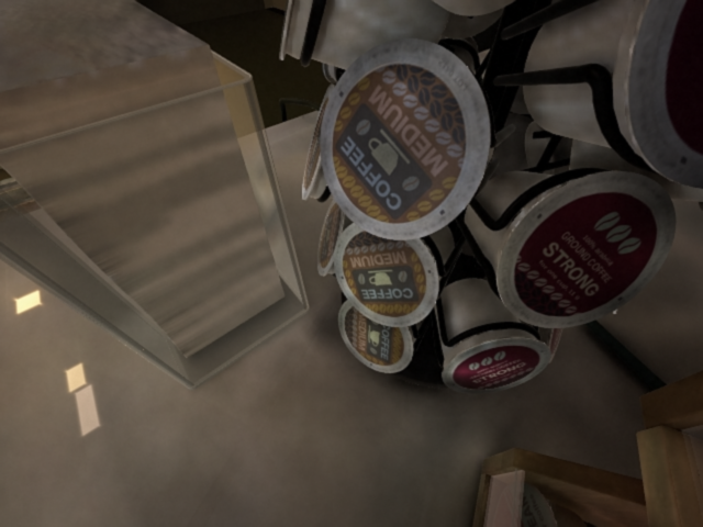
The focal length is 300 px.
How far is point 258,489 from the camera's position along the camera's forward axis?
17.4 cm

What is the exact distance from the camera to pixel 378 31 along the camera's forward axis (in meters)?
0.086

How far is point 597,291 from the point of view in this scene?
0.092 metres

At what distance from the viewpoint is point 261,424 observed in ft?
0.640

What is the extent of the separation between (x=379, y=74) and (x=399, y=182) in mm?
28

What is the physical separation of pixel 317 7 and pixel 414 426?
214 millimetres

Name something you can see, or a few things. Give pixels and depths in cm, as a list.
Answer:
- clear rectangular container (205, 193): 12.8 cm

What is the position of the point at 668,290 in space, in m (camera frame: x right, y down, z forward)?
(0.271, 0.023, 0.253)

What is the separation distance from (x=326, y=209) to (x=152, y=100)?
21.8cm

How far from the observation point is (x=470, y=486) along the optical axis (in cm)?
17.2

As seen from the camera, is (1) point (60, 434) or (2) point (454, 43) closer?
(2) point (454, 43)

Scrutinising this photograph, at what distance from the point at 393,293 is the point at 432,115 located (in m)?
0.073

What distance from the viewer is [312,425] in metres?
0.194

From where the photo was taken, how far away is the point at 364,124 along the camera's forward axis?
3.25 inches

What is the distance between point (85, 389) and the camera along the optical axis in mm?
212

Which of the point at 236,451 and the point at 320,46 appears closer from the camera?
the point at 320,46

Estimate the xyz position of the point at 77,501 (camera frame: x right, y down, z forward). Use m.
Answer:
(-0.160, 0.138, 0.172)
